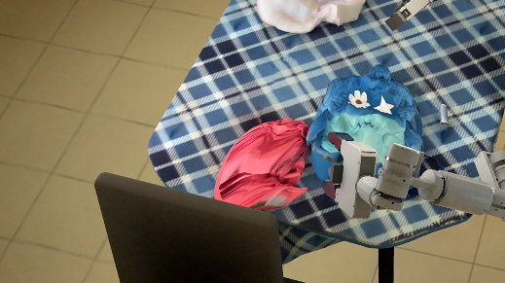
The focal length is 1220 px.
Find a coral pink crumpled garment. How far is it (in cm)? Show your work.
Position in the image: (259, 152)
Edge pixels: (222, 161), (304, 165)
Span in pixels = √((304 - 222)² + (165 - 161)²) = 82 px
True span ≈ 20.4 cm
Distance = focal length · true span / span in pixels = 1220 · 20.4 / 82 = 303.5 cm
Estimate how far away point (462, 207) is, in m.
2.555
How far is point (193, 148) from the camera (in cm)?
307.6
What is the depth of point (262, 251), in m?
2.717
